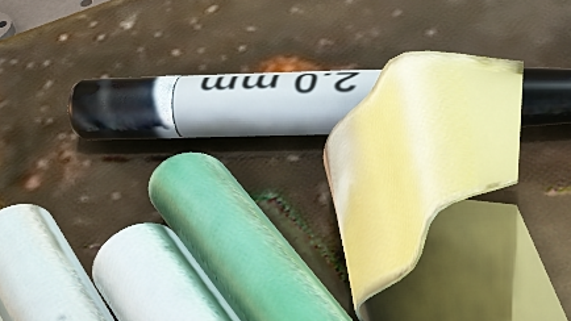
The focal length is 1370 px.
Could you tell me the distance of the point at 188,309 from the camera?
0.281 meters

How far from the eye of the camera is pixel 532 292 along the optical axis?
0.947 feet

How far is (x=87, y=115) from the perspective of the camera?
0.344m

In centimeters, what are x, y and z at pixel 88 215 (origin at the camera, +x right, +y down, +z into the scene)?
(-4.8, 1.3, 33.8)

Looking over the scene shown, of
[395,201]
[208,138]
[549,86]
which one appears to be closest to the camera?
[395,201]

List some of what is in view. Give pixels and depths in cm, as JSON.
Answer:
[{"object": "marker", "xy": [315, 90], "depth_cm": 32.8}, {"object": "short white pipe", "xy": [150, 286], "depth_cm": 28.8}]

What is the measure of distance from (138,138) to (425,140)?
10.2cm

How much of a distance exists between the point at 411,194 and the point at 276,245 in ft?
0.125

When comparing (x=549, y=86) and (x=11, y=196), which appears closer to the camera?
(x=549, y=86)

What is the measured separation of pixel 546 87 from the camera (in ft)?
1.026

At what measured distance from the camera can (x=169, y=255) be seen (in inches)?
11.60

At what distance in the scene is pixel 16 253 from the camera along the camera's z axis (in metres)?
0.304

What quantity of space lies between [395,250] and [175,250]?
53 mm

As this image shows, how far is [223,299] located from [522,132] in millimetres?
86

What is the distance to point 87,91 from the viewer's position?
345 millimetres

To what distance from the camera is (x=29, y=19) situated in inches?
48.13

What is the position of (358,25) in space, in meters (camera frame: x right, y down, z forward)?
(0.019, -0.036, 0.364)

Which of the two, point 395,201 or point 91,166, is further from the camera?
point 91,166
